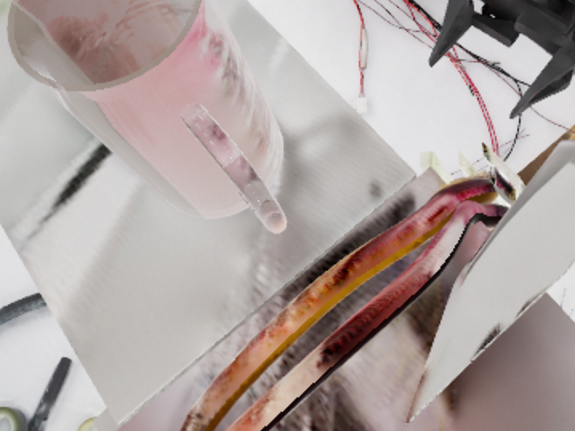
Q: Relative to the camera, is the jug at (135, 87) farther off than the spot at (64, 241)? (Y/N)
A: N
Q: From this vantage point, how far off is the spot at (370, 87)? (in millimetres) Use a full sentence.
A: The camera is separated from the spot at (370, 87) by 825 millimeters.
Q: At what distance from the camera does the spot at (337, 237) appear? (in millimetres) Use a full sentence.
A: The camera sees the spot at (337, 237) at a depth of 391 millimeters.
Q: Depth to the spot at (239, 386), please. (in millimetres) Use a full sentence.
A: The spot at (239, 386) sits 357 millimeters from the camera.
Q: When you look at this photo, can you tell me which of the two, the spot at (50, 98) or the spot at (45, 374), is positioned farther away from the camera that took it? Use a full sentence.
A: Of the spot at (50, 98) and the spot at (45, 374), the one farther from the camera is the spot at (45, 374).
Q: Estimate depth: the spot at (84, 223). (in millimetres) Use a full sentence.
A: The picture puts the spot at (84, 223) at a depth of 430 millimeters.
